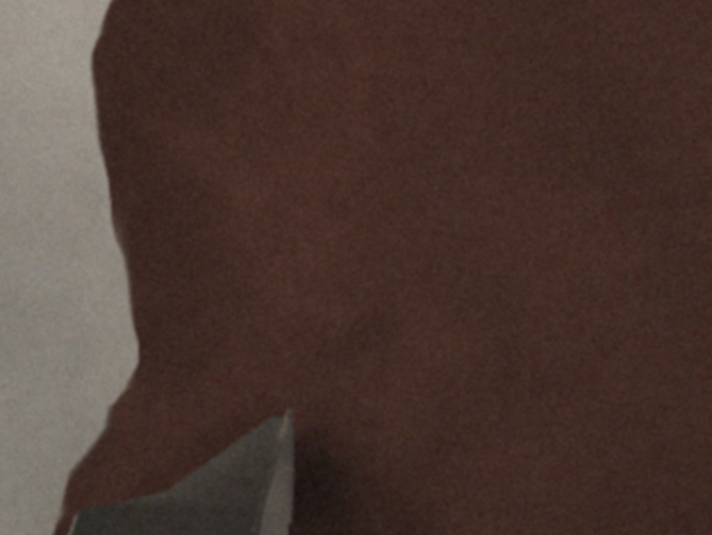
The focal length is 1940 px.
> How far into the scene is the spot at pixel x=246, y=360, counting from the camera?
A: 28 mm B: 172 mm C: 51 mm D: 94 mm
B
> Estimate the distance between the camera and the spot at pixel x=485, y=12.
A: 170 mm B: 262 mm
A
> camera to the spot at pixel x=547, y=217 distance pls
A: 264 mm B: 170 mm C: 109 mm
B
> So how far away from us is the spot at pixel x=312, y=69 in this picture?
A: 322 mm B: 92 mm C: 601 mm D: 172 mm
D
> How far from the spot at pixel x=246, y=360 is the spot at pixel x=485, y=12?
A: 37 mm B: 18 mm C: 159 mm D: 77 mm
A
